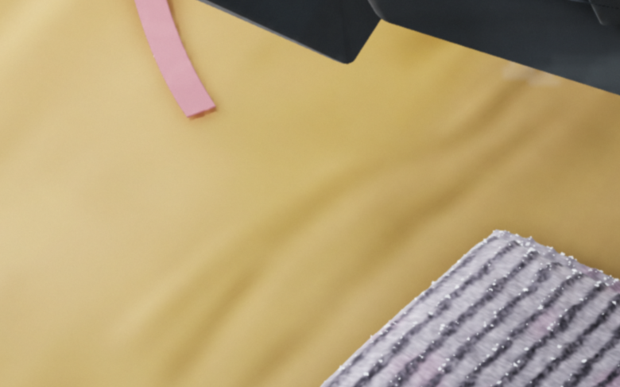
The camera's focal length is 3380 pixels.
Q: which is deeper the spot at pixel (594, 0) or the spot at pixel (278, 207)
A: The spot at pixel (278, 207).
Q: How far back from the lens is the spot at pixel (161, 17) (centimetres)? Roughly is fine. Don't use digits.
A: Sixty-eight centimetres.
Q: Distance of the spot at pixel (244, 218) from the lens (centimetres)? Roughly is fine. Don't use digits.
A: Sixty-four centimetres.
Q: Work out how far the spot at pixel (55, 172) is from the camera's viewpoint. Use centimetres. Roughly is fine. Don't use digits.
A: Sixty-five centimetres.
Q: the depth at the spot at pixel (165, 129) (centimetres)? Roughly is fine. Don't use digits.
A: Sixty-six centimetres.
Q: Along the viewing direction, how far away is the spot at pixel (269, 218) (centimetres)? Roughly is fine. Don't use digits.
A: Sixty-four centimetres.
